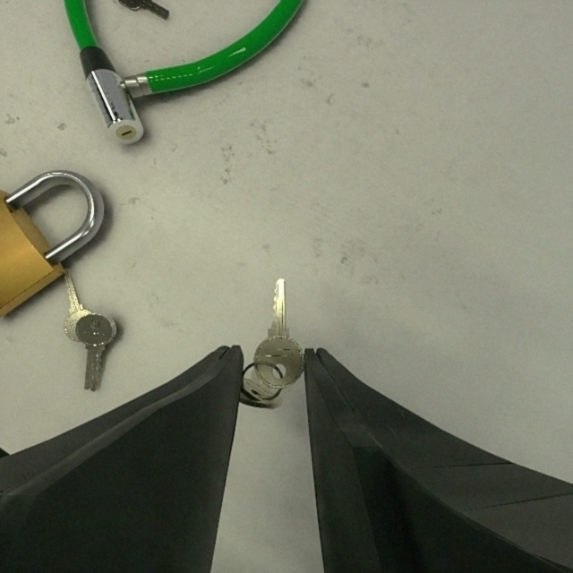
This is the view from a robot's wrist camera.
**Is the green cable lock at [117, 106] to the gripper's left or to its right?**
left

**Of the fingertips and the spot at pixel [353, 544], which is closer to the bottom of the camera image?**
the spot at pixel [353, 544]

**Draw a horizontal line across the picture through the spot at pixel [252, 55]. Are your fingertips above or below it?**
below

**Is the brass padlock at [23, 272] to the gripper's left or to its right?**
left

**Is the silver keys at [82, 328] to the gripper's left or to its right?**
left

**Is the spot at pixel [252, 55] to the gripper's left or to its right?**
left

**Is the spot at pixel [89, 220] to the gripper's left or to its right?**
left

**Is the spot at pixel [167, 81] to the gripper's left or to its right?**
left

